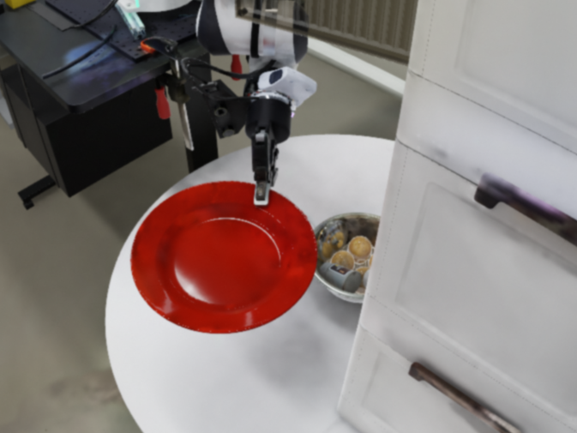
<question>Does a 7 inches opening suffice to grasp the red dish across its width?
a: Yes
b: No</question>
<answer>b</answer>
<question>Depth check: which is nearer the camera, the red dish or the white storage cabinet near (519, 266)?
a: the red dish
b: the white storage cabinet</question>
<answer>b</answer>
<question>Could you tell me how far apart the red dish near (192, 238) and the white storage cabinet near (519, 266) really are?
a: 93.5 inches
b: 55.6 inches
c: 19.7 inches
d: 33.1 inches</question>
<answer>c</answer>
